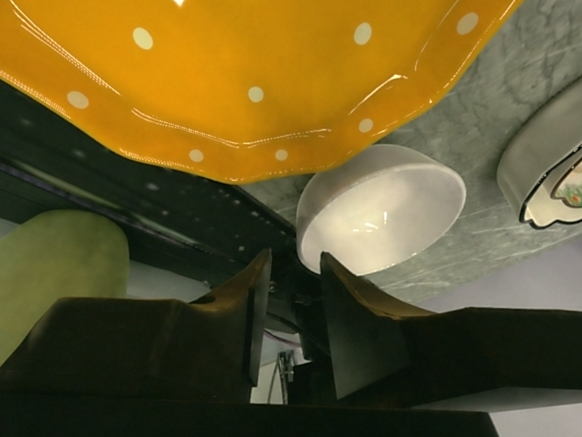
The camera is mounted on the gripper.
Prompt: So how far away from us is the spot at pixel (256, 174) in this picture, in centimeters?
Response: 11.9 cm

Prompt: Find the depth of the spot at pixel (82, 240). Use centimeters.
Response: 13.9 cm

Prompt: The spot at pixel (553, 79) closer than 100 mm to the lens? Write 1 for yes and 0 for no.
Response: 0

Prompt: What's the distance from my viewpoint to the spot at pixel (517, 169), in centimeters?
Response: 18.3 cm

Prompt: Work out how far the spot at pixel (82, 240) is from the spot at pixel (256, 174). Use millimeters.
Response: 119 mm

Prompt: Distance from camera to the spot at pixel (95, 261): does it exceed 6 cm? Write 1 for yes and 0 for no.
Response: 1

